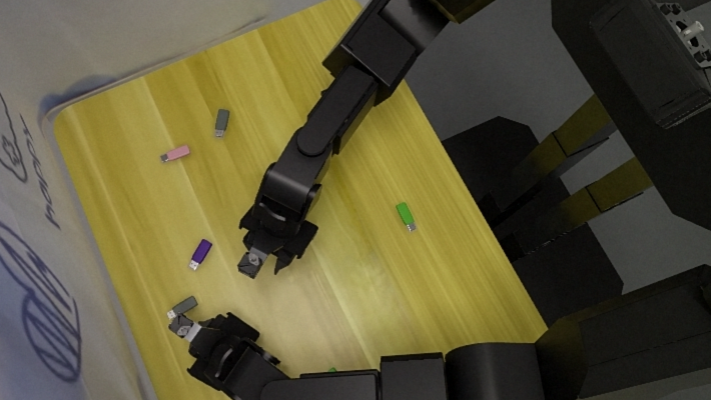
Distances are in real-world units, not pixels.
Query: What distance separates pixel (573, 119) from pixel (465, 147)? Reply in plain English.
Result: The segment joining pixel (573, 119) and pixel (465, 147) has a length of 29.8 in.
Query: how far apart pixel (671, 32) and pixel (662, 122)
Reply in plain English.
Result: distance from pixel (671, 32) to pixel (662, 122) is roughly 2.2 in
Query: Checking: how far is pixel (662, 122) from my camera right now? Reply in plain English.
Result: From the lens, pixel (662, 122) is about 14.8 in away.
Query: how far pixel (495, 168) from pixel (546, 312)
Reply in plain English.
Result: A straight line from pixel (495, 168) to pixel (546, 312) would be 15.6 in long.
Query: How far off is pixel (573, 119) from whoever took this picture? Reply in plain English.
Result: The scene depth at pixel (573, 119) is 31.5 in.
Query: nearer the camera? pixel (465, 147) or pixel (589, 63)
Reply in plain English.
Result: Weighing pixel (465, 147) against pixel (589, 63) for camera distance, the nearer is pixel (589, 63).
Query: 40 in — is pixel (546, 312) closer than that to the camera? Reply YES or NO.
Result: NO
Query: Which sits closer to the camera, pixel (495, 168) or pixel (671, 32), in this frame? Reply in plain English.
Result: Measured from the camera, the closer of pixel (495, 168) and pixel (671, 32) is pixel (671, 32).
